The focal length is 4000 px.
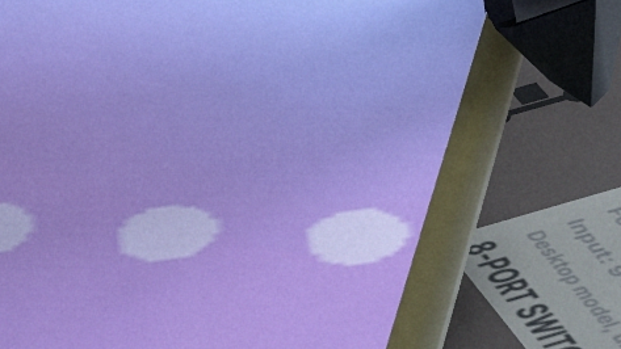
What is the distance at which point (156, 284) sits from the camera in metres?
0.385

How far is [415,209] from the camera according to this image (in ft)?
1.286

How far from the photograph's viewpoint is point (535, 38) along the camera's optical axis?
0.413 m

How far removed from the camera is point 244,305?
38.0 centimetres

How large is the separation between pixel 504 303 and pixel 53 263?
0.222 feet

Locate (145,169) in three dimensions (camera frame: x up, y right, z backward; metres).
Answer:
(0.000, -0.017, -0.403)

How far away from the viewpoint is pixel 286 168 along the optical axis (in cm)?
40.1

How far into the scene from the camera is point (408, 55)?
0.418 m

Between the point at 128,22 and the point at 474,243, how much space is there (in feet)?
0.162

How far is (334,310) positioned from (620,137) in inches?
3.82

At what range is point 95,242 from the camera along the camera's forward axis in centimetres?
39.3

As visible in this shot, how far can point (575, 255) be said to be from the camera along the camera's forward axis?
0.446 meters

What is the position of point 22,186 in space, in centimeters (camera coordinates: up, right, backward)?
(-0.1, -2.9, -40.3)

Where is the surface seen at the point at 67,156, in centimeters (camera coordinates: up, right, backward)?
(0.2, -2.5, -40.7)

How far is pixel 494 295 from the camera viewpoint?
0.441m

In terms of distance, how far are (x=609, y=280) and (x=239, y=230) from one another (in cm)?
6.4
